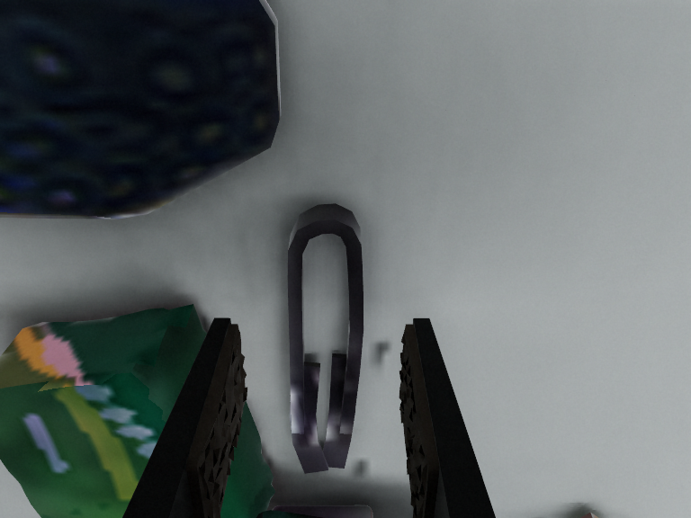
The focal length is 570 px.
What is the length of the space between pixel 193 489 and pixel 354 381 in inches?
3.18

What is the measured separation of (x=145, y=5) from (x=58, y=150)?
0.032 m

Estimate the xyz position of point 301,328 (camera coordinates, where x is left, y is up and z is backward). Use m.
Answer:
(0.013, -0.020, -0.167)

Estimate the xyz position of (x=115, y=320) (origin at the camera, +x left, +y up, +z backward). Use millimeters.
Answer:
(68, -18, -169)

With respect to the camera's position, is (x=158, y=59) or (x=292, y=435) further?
(x=292, y=435)

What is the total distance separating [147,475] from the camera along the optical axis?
10.0 cm

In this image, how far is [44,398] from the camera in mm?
151

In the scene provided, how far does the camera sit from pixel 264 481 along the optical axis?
20.7 cm

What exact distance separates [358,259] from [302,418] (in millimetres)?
67

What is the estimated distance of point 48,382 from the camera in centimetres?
14.9

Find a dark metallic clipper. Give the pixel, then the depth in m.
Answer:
[309,439], 0.200 m

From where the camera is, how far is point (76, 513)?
0.179 metres

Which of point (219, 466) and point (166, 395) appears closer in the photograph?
point (219, 466)

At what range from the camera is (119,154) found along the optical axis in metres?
0.113

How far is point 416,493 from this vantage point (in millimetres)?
114

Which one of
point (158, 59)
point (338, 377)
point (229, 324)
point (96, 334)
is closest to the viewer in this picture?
point (158, 59)

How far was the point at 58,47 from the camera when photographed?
0.328 ft
